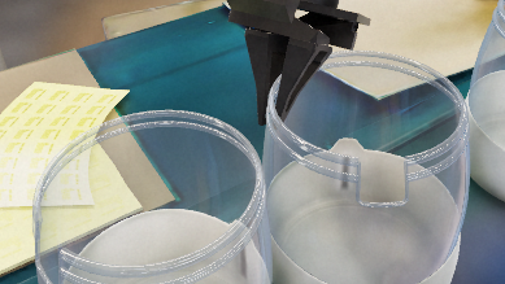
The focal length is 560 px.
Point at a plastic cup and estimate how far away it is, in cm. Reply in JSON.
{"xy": [177, 188], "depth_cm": 46.7}
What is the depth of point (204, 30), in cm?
88.8
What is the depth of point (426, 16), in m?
0.89
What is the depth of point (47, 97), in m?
0.74
